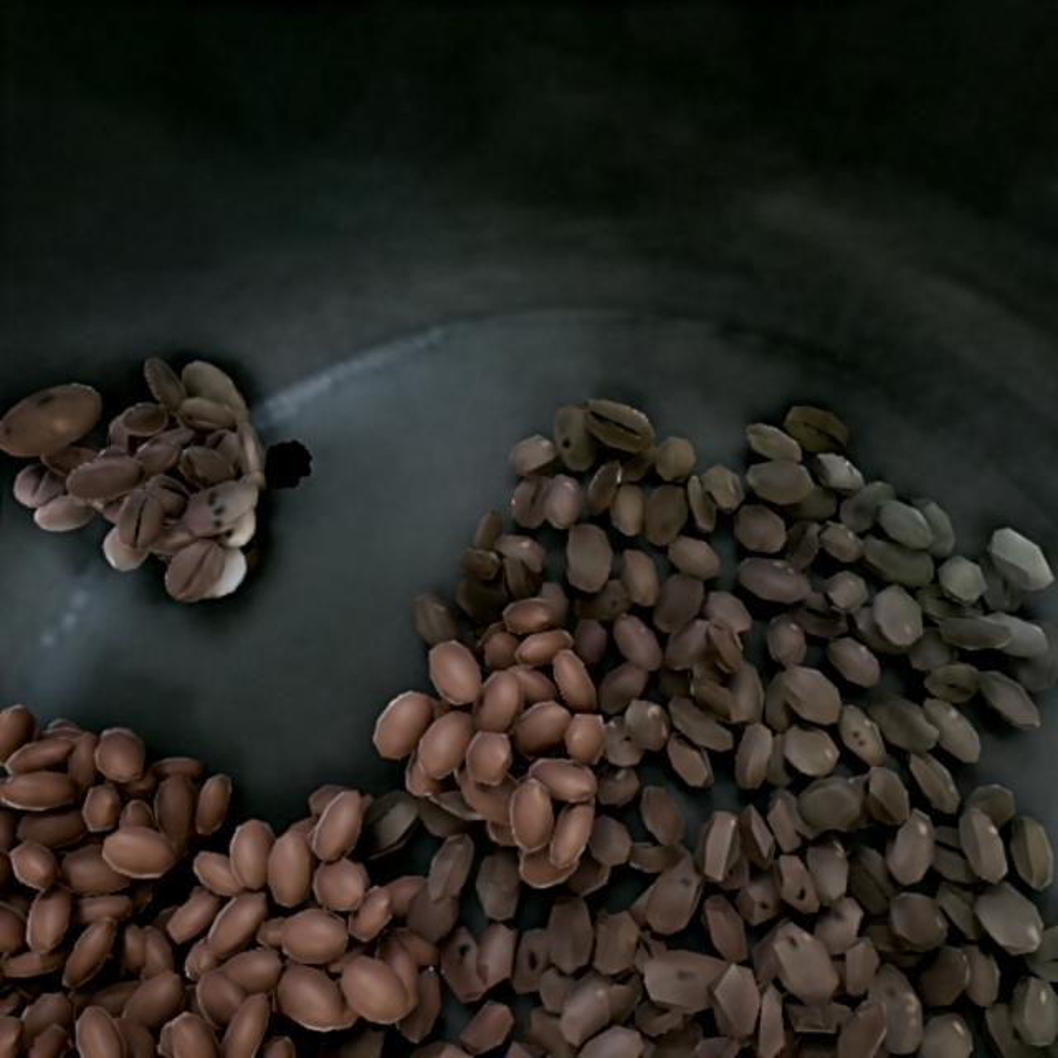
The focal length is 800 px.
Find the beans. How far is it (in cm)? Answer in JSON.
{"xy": [45, 786], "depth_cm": 11.2}
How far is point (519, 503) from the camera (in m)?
0.134
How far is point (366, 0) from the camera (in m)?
0.104
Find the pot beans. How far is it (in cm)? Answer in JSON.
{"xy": [713, 648], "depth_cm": 11.8}
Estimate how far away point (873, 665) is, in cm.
12.2
